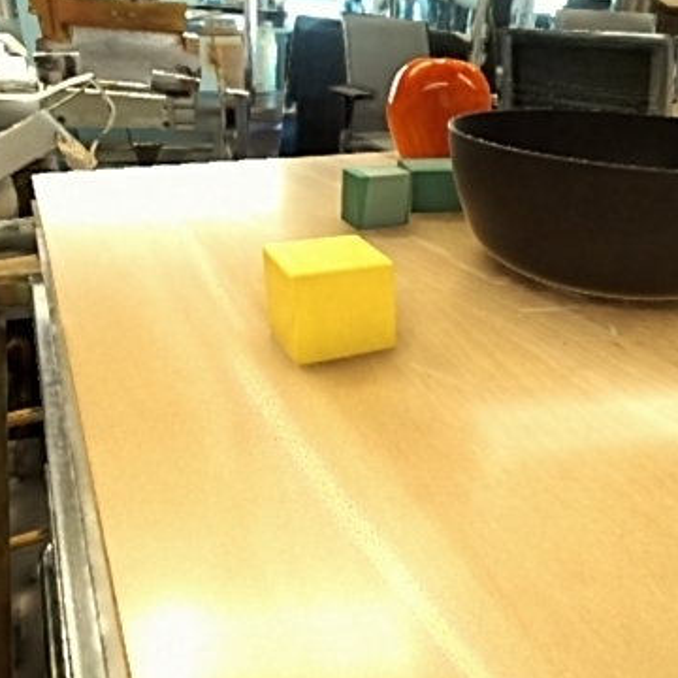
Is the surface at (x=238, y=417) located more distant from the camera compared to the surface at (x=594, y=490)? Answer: yep
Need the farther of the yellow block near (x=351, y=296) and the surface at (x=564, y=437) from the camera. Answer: yellow block near (x=351, y=296)
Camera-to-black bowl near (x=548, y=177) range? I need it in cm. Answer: 24.2
